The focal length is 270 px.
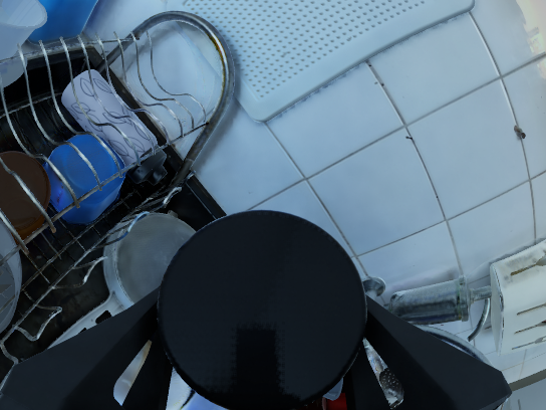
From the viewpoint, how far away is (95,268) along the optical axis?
287 mm

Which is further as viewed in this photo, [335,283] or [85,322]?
[85,322]

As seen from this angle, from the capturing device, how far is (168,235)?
0.334m

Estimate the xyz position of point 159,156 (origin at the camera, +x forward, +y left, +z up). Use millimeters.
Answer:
(342, 156, 69)

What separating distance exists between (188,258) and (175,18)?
12.43 inches

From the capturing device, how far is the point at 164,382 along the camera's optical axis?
0.251ft

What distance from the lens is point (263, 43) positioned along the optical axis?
27.9 cm

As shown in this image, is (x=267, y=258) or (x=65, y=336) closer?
(x=267, y=258)

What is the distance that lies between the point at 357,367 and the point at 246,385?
5.0 centimetres

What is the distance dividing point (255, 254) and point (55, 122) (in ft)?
1.407

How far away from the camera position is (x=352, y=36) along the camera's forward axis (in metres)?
0.252

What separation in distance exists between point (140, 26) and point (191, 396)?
48.7 cm

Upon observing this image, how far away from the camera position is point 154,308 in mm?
74

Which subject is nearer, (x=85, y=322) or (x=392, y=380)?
(x=85, y=322)

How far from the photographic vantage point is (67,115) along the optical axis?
326 millimetres

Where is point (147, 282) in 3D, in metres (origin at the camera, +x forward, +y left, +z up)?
(0.290, 0.152, -0.094)

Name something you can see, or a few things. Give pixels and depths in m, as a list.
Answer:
- black cup (237, 290): 0.067 m
- dish drying rack (200, 144): 0.337 m

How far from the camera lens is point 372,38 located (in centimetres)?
24.7
